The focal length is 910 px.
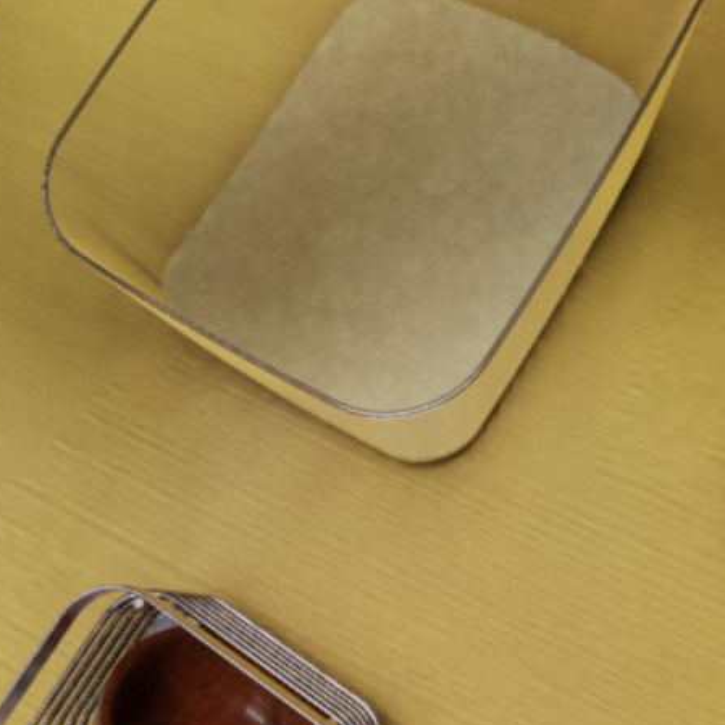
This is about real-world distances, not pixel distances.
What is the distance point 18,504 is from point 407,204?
210mm

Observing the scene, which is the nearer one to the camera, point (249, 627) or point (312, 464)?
point (249, 627)

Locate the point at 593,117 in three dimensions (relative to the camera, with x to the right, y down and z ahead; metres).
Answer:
(0.097, -0.103, 0.381)

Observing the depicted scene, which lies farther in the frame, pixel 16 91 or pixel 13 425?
pixel 16 91

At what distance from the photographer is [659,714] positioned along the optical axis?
1.084ft

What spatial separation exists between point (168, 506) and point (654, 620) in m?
0.20

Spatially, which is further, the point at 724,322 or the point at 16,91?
the point at 16,91

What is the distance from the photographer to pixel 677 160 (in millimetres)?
388

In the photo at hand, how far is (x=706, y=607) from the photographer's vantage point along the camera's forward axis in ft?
1.11

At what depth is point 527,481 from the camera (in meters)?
0.36

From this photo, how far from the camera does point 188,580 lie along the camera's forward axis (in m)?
0.37

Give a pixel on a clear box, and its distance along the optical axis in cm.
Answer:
(215, 15), 33.7 cm

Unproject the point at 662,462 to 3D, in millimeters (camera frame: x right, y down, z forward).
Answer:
(117, 39, 355)

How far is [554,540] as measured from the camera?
0.35 metres

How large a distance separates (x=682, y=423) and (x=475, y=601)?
0.11 metres

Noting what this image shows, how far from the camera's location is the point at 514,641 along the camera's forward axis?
34.5 centimetres

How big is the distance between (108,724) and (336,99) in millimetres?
266

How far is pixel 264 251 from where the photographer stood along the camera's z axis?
38.5 cm
